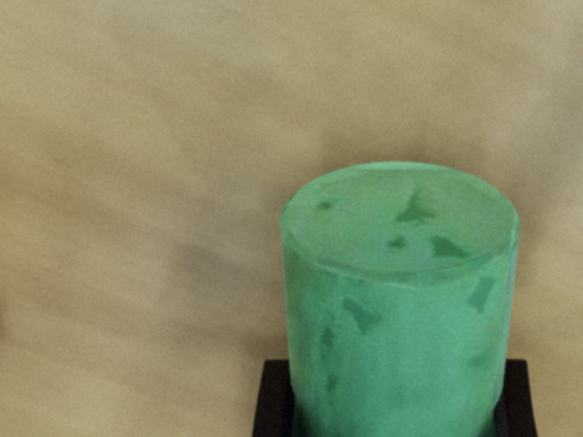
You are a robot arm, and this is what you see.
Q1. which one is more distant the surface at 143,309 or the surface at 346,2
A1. The surface at 143,309

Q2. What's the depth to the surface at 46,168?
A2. 16.6 centimetres

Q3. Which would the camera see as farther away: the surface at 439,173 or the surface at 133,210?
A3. The surface at 133,210

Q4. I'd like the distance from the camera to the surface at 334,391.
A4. 12.7 centimetres

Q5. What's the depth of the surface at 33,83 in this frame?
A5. 15.8 centimetres

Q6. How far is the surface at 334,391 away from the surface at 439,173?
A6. 4.0 centimetres

